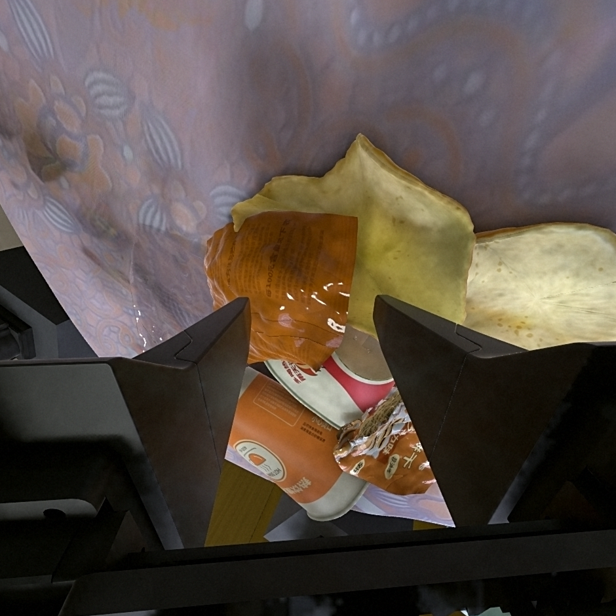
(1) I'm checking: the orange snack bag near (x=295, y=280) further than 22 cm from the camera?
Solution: no
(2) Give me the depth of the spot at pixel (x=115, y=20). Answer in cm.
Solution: 17.1 cm
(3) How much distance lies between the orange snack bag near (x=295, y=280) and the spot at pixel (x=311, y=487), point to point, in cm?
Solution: 16.9 cm
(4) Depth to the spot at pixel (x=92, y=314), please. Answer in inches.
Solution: 12.2 in
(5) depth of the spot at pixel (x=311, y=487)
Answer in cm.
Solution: 21.4 cm
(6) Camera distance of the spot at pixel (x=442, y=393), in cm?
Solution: 7.2 cm
